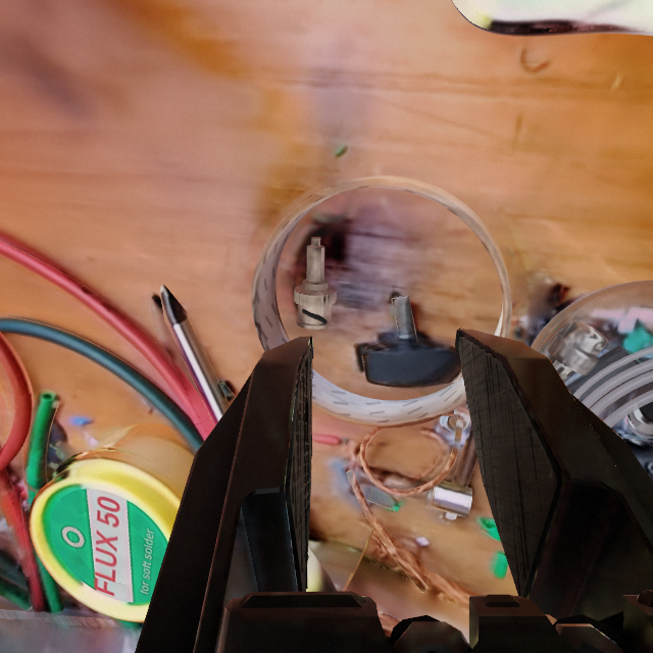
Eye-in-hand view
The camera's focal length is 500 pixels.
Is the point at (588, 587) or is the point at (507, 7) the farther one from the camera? The point at (507, 7).
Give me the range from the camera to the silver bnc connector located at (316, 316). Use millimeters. About 169 mm.
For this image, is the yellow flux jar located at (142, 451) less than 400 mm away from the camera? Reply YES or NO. YES.
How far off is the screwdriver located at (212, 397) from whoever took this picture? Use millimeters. About 192 mm.
